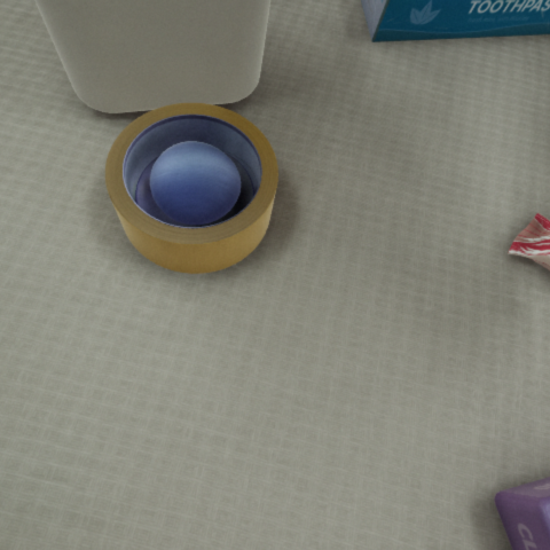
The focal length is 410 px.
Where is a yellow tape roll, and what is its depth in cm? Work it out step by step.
Pixel: (261, 157)
Opposite edges: (191, 103), (191, 273)
Span in pixels = 273 - 103 = 170 px
Actual span ≈ 10.2 cm
Depth = focal length × actual span / span in pixels = 410 × 10.2 / 170 = 24.6 cm
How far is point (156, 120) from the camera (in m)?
0.242
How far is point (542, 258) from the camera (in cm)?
26.4
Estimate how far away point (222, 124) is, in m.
0.248
